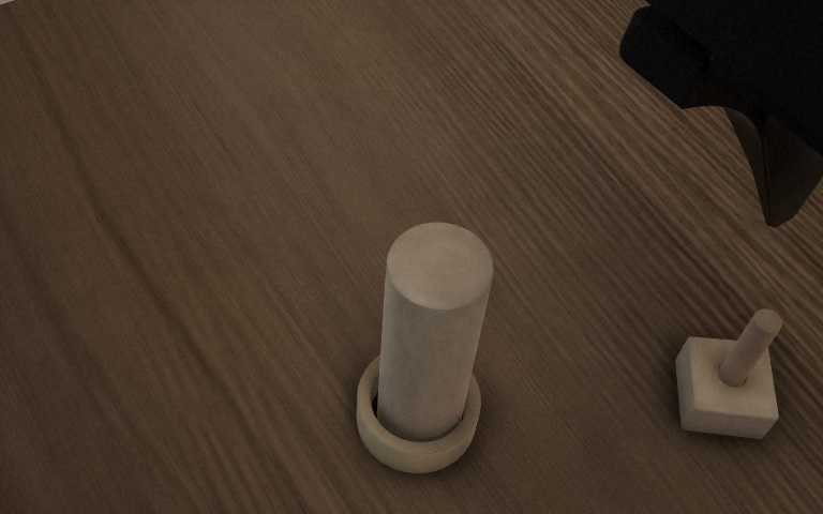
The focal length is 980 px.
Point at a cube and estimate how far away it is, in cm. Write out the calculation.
Location: (759, 397)
Opposite edges: (677, 383), (774, 391)
Apparent size = √((774 − 677)² + (391 − 383)²) = 97 px
Real size ≈ 3.3 cm
Depth = focal length × real size ÷ apparent size = 980 × 3.3 ÷ 97 = 33.3 cm
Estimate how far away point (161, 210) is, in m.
0.39
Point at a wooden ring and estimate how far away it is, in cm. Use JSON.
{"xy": [434, 456], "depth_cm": 31.8}
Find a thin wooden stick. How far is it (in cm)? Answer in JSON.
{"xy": [735, 364], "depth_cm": 32.6}
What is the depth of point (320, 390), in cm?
34.5
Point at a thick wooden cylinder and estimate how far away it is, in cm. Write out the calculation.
Location: (431, 394)
Opposite edges: (382, 329), (479, 335)
Apparent size = √((479 − 382)² + (335 − 329)²) = 97 px
Real size ≈ 2.8 cm
Depth = focal length × real size ÷ apparent size = 980 × 2.8 ÷ 97 = 28.3 cm
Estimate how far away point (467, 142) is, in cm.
41.7
